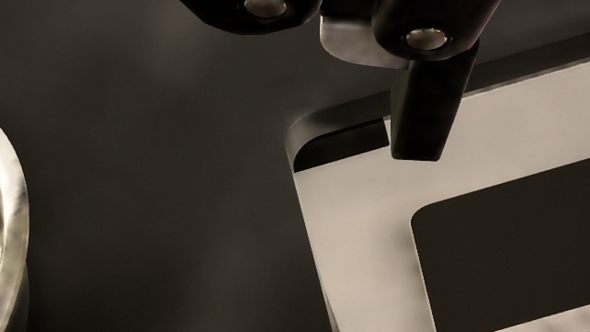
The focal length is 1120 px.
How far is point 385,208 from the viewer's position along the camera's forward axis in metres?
0.27

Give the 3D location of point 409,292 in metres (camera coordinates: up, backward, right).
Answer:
(-0.034, -0.303, 0.031)

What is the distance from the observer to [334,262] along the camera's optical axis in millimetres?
286

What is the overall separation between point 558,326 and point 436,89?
213mm

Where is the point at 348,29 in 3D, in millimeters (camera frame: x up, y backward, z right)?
(16, -134, 6)

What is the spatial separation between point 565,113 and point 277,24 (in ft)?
0.50

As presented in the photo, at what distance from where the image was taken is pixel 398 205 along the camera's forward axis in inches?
10.79

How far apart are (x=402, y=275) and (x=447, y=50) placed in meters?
0.18

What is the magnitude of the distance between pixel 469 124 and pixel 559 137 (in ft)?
0.08

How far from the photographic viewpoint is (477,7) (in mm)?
117

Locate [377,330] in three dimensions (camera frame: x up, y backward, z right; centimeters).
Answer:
(-4.6, -31.3, 2.3)

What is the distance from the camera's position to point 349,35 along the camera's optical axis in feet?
0.45

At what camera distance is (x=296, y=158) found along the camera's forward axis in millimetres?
254

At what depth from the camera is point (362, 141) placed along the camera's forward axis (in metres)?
0.25

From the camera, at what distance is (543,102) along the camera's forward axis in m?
0.26

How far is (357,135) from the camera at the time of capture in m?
0.25
